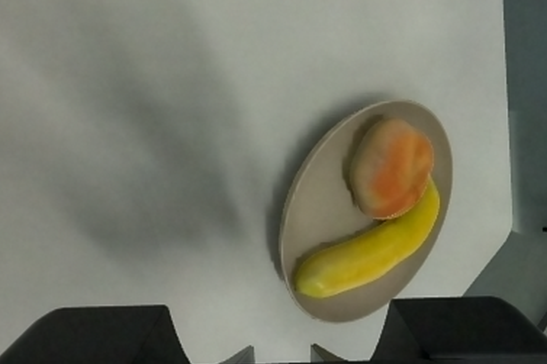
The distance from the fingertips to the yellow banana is 14.4 cm.
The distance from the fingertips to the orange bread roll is 16.1 cm.
